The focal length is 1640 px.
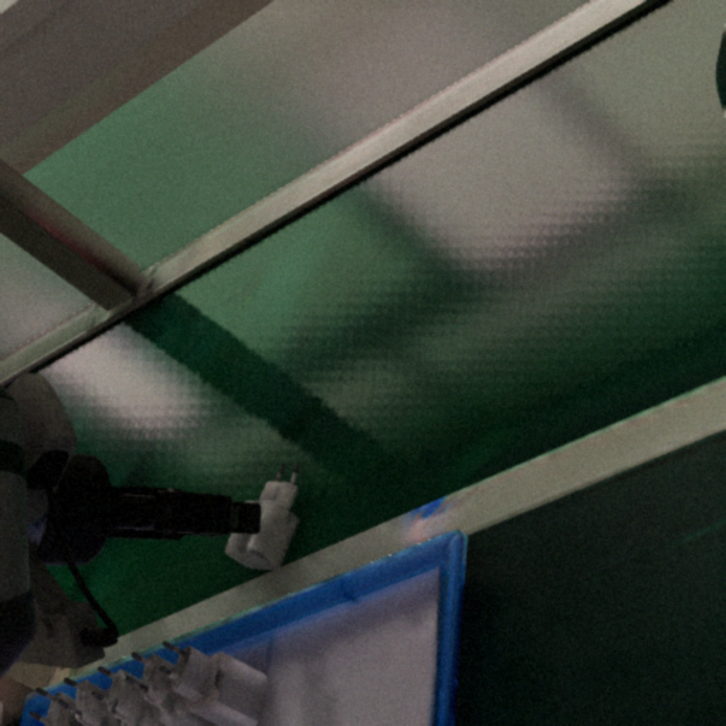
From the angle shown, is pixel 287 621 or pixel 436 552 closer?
pixel 436 552

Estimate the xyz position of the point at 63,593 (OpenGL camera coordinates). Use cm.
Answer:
(-18.9, -14.5, -103.2)

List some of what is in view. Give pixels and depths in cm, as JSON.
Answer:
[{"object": "blue tray", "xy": [219, 631], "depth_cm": 115.1}, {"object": "white charger", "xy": [251, 553], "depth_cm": 117.8}]

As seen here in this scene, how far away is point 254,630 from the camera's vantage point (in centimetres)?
113.7

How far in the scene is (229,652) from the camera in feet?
3.782

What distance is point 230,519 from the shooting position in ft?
3.645

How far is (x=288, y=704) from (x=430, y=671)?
0.128m

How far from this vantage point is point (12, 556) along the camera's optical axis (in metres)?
0.908

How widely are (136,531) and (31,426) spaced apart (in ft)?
0.433

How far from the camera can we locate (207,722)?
43.47 inches

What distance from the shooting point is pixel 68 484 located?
3.475 ft

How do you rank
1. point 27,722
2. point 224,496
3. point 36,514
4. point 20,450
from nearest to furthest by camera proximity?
point 20,450 → point 36,514 → point 224,496 → point 27,722

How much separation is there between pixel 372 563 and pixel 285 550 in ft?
0.452

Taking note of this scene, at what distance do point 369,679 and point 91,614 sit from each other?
0.595 feet

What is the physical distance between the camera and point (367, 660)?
1057 mm

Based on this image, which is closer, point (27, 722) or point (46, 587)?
point (46, 587)

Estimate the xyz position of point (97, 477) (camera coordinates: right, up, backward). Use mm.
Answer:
(-175, -75, -1078)

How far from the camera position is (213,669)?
1.087 metres
